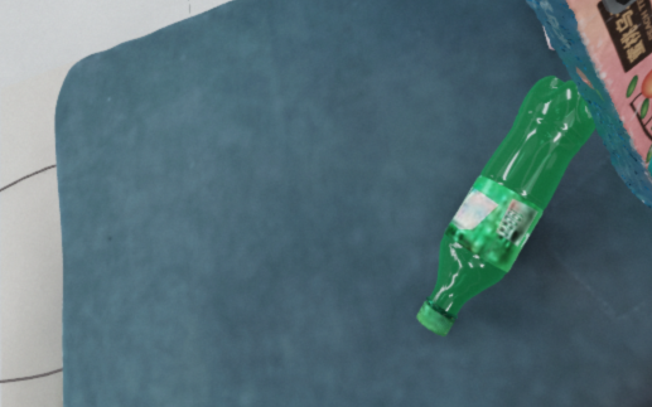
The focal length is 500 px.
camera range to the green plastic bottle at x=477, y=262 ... 0.42m
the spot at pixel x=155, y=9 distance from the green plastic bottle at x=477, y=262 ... 1.56m
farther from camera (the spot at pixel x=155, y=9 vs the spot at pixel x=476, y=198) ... the spot at pixel x=155, y=9
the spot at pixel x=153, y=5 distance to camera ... 1.64m
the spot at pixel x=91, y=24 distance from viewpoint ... 1.74m
